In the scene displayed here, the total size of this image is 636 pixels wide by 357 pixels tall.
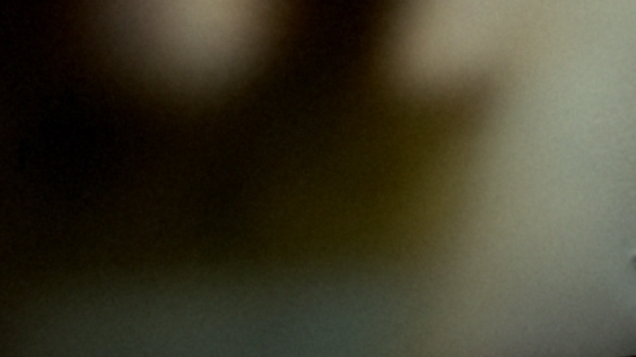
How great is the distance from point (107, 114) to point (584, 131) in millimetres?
929

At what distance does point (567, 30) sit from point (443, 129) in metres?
0.30

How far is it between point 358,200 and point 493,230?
12.90 inches

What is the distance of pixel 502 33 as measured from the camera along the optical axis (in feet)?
5.50

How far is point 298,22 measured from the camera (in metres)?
1.49

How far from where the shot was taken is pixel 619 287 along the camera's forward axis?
82.70 inches

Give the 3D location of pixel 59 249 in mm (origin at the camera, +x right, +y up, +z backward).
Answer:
(-381, -105, -1466)

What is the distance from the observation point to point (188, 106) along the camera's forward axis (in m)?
1.47

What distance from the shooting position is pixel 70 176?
4.687 ft

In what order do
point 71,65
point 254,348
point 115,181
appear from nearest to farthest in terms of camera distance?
point 71,65 < point 115,181 < point 254,348

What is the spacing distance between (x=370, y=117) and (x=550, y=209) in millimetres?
496

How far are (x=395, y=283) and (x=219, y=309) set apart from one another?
34.8cm

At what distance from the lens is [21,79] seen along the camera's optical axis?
134.3 cm

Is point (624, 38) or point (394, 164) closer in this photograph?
point (394, 164)

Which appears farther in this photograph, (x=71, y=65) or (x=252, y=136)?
(x=252, y=136)

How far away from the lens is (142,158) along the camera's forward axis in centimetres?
146.7

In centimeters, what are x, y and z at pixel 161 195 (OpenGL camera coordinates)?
(-23.8, -2.7, -150.6)

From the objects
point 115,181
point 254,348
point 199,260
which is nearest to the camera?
point 115,181

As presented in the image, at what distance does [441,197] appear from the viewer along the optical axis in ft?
5.78

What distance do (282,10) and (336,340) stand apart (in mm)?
639

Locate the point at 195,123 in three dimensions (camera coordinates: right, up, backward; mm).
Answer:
(-182, 82, -1483)

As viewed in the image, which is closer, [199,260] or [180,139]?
[180,139]

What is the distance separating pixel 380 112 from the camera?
162.6 centimetres
